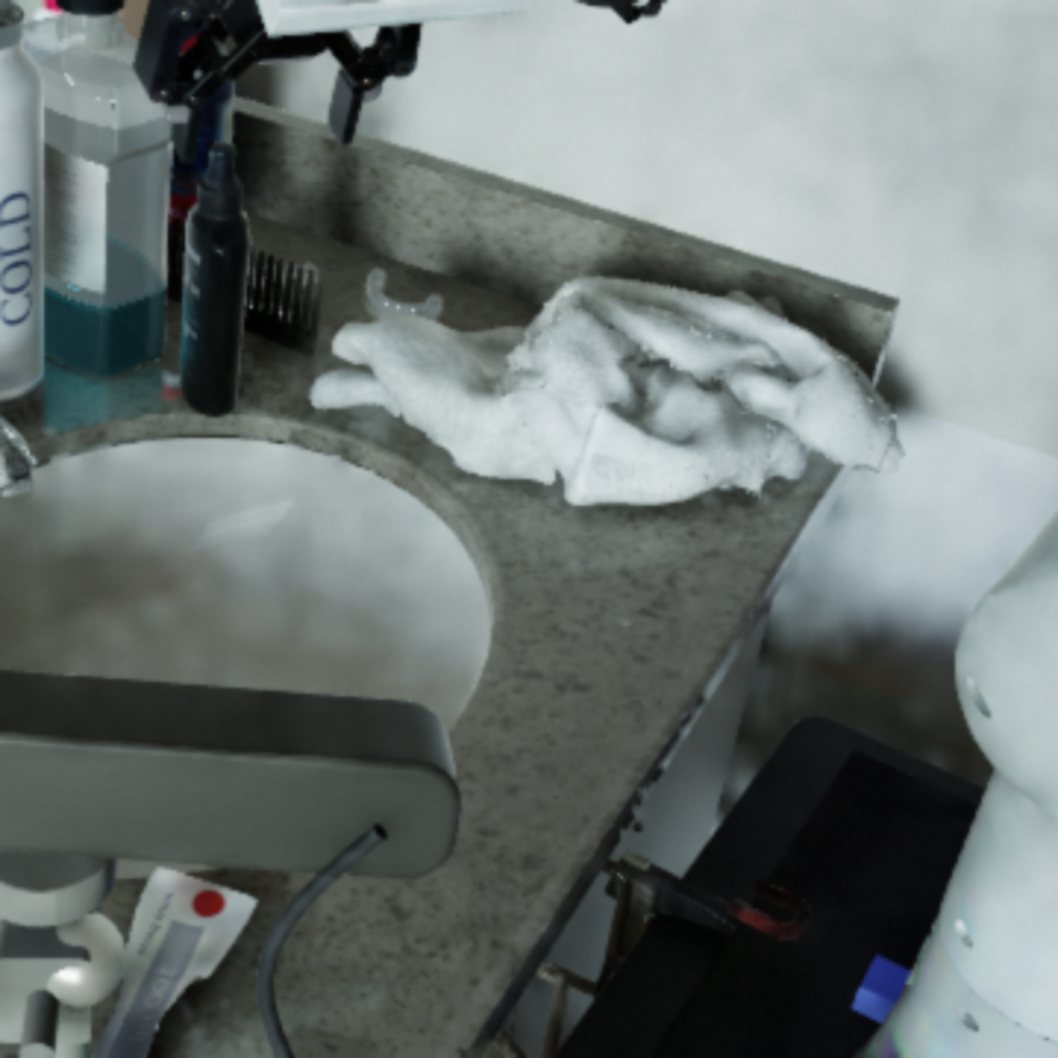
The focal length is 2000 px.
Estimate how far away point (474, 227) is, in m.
1.41
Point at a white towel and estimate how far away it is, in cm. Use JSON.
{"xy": [642, 442], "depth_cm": 118.9}
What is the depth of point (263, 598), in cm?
130.5
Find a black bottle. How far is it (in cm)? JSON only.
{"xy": [207, 268], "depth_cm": 121.0}
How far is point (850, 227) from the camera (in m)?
1.28
